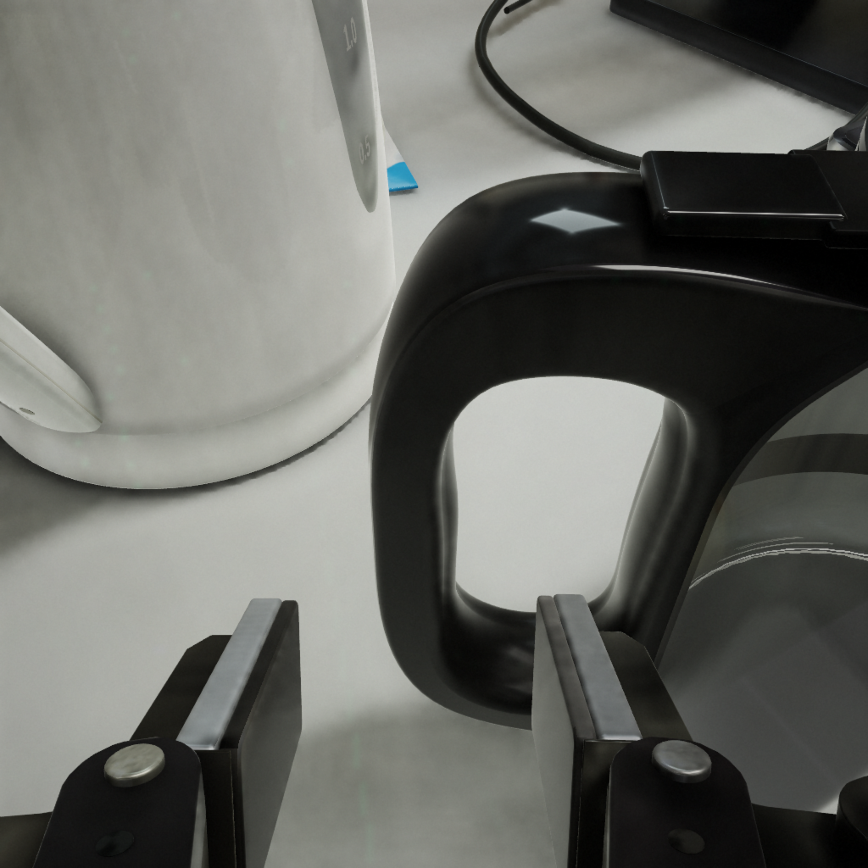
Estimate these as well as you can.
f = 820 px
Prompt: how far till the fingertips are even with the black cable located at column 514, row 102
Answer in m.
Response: 0.381 meters

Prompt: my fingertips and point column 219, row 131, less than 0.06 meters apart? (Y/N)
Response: N

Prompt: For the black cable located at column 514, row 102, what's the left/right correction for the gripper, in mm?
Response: right: 48 millimeters

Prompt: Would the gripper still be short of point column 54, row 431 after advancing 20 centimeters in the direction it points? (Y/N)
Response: N

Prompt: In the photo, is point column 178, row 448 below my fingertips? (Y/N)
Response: N

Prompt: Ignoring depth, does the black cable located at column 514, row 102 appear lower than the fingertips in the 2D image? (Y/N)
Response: N

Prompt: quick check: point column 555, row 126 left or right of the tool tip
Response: right

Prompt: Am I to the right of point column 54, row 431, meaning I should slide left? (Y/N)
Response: Y

